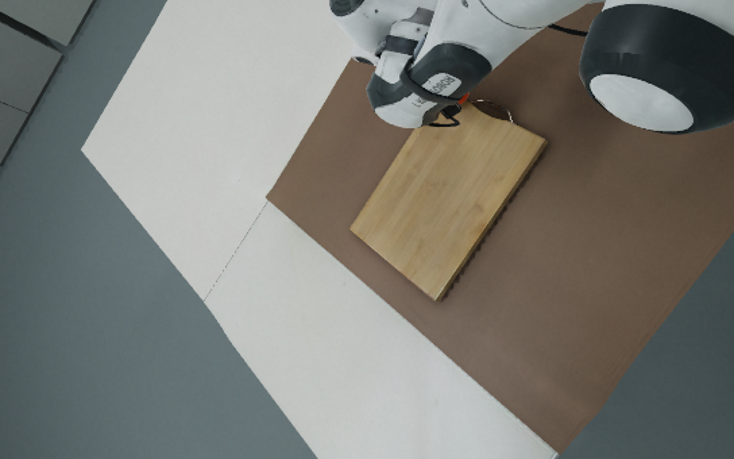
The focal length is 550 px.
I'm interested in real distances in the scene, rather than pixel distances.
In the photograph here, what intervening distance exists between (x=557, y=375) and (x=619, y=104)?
0.56 metres

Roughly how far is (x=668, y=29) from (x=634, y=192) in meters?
0.56

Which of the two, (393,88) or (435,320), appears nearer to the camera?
(393,88)

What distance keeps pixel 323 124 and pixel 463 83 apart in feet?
2.29

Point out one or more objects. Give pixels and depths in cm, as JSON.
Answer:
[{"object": "light wooden cutting board", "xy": [432, 240], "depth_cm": 97.0}]

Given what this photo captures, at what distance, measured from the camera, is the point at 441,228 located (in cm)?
96.6

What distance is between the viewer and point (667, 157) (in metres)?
0.81

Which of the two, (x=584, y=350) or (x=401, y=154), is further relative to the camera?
(x=401, y=154)

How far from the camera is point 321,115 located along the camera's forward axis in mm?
1225

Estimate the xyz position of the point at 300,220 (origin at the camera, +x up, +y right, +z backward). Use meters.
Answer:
(0.019, -0.141, -1.174)

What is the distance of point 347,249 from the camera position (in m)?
1.09

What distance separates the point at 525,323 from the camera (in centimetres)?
86.2

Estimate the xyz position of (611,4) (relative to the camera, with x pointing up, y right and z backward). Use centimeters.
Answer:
(14.3, 15.5, -34.9)

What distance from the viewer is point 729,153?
76.8 cm

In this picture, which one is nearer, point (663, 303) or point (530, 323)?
point (663, 303)

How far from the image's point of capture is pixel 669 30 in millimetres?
311

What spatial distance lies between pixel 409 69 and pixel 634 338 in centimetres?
49.9

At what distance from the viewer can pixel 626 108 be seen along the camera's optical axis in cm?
35.2
